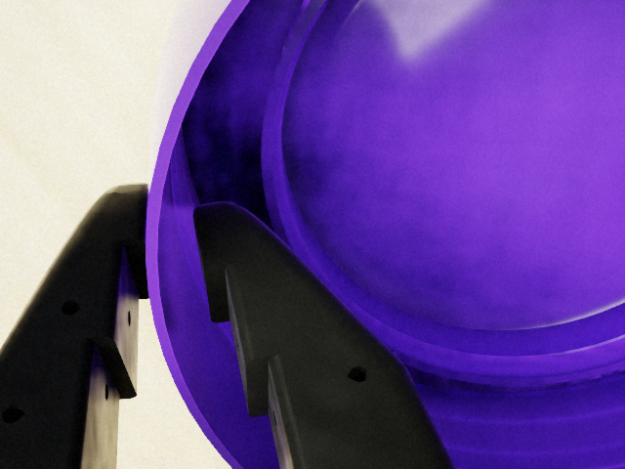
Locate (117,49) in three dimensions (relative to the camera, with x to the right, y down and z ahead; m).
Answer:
(-0.033, -0.032, 0.119)

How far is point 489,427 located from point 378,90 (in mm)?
54

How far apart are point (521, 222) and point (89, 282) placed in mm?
61

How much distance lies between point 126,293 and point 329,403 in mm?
24

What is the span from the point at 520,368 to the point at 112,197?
62mm

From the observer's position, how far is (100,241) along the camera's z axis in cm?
6.7

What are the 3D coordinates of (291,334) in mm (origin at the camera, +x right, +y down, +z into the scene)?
(-2, 9, 61)

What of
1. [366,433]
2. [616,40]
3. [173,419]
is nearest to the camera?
[366,433]

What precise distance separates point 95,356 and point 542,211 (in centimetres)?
6.4

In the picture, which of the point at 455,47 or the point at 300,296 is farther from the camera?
the point at 455,47

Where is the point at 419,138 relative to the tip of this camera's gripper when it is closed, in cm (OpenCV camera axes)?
(1.8, -1.0, 1.5)

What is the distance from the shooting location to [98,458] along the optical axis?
0.059 meters

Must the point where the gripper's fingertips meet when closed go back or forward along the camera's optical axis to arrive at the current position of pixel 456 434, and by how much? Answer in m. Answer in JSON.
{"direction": "forward", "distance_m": 0.026}

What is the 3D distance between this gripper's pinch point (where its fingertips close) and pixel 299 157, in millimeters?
20

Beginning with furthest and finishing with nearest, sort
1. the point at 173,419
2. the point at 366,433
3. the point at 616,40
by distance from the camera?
the point at 173,419, the point at 616,40, the point at 366,433

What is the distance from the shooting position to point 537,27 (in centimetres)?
8.4

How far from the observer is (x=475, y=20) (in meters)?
0.084

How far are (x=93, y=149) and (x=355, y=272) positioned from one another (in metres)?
0.058

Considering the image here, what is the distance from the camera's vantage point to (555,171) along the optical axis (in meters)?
0.093

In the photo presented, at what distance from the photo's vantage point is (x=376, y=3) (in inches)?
3.34

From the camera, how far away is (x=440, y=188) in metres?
0.096

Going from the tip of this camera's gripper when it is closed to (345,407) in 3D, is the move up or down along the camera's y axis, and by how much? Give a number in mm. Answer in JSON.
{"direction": "down", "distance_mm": 17}

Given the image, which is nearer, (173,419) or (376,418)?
(376,418)

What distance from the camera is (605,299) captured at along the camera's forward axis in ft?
0.342

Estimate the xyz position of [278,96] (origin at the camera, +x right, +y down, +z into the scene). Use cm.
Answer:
(-0.4, -1.6, 7.9)

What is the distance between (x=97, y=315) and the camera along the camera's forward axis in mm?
61

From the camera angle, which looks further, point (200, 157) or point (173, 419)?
point (173, 419)
